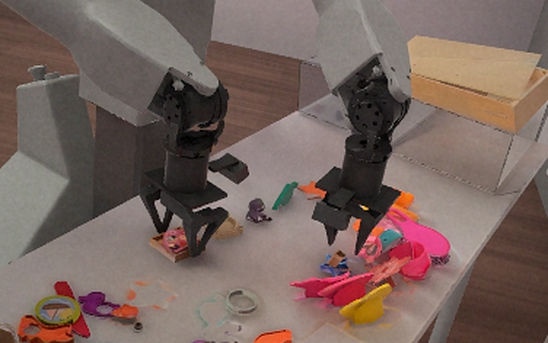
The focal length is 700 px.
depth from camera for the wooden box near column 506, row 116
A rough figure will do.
1.2m
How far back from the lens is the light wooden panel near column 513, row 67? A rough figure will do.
1.4m
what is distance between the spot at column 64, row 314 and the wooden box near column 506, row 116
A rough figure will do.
0.8m
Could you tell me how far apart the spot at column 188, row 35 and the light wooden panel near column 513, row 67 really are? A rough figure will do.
0.7m
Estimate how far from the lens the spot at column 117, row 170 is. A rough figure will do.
1.3m
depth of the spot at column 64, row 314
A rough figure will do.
0.8m
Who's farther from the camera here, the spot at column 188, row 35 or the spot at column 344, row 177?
The spot at column 188, row 35
